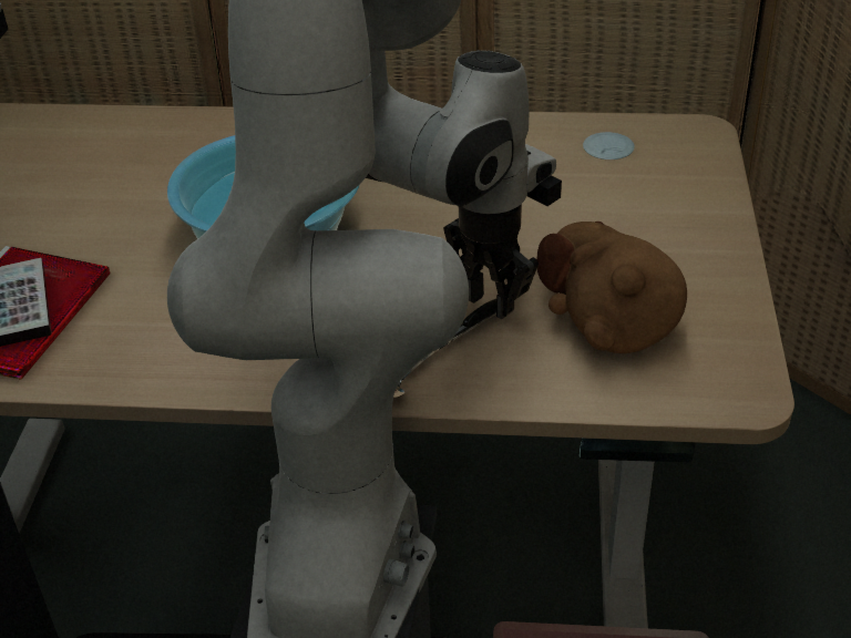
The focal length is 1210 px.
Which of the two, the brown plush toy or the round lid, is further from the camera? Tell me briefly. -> It would be the round lid.
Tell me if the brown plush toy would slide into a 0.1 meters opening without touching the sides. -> no
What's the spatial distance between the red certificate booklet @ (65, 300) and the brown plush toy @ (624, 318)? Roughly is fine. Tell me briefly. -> Looks like 0.7 meters.
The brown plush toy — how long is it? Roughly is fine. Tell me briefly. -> About 0.2 meters.
